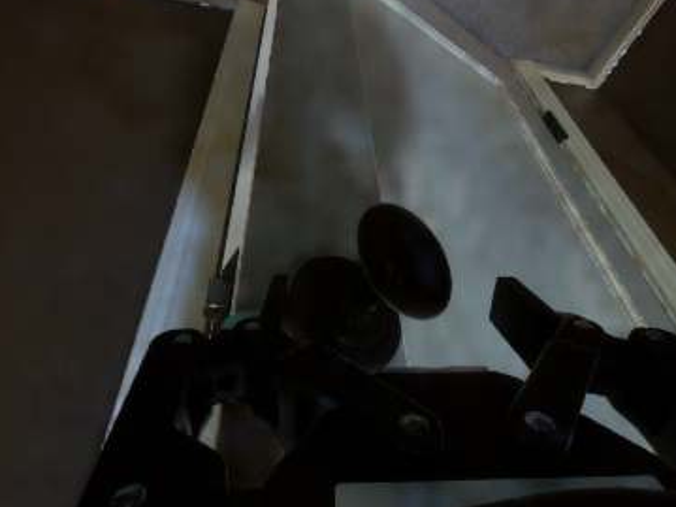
The scene depth at the spot at (100, 85) is 0.59 m.
The scene depth at the spot at (96, 357) is 0.34 m.
Relative to the camera, the spot at (360, 310) sits at a depth of 0.18 m.
